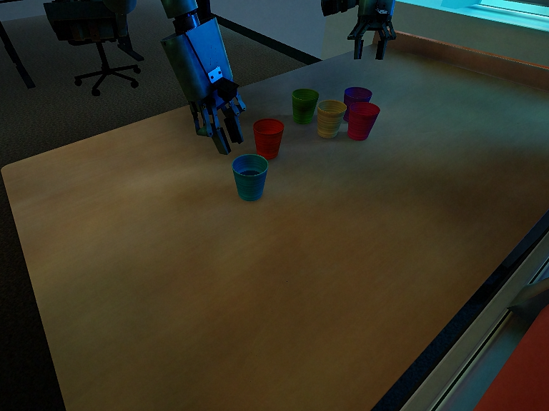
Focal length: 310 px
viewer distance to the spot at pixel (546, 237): 59.8cm
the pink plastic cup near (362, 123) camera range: 83.1cm
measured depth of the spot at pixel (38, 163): 74.5cm
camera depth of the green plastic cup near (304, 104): 87.7cm
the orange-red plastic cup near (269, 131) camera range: 80.6cm
